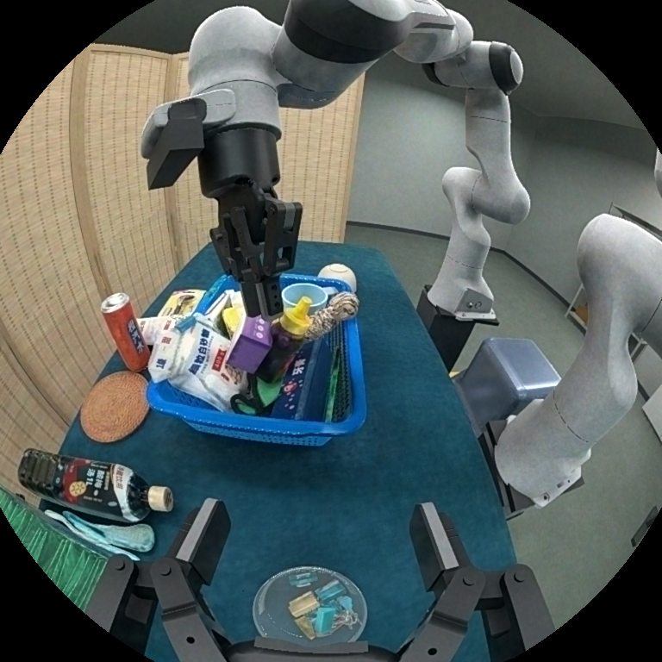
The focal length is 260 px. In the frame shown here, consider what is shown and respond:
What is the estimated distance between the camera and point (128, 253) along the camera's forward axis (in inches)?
34.99

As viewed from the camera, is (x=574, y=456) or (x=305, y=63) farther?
(x=574, y=456)

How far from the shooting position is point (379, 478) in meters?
0.306

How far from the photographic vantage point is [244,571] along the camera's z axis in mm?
190

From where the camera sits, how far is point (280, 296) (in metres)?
0.229

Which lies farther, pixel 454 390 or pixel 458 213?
pixel 458 213

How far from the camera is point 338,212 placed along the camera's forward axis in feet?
4.412

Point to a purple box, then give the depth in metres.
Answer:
(251, 350), 0.332 metres

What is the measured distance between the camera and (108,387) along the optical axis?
0.343 meters

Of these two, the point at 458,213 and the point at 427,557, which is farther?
the point at 458,213

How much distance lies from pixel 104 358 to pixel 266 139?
119.8cm

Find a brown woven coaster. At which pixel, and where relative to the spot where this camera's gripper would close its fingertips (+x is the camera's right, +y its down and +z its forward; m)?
(121, 411), offset (-0.341, 0.051, 0.217)

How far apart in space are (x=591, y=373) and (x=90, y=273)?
1.395m

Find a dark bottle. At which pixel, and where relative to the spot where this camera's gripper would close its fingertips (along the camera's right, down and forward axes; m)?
(119, 498), offset (-0.227, 0.101, 0.074)

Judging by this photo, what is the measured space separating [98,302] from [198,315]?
0.875 m

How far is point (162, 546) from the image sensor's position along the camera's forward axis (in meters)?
0.185

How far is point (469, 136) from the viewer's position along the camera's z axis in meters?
0.407

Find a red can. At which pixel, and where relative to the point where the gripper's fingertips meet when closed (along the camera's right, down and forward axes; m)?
(140, 352), offset (-0.338, -0.043, 0.277)

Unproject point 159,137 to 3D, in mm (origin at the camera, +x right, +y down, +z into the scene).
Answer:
(-126, -142, 122)

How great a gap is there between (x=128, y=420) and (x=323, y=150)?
1364 millimetres

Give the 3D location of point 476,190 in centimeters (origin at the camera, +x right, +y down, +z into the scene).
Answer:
(34.1, -32.9, 47.8)
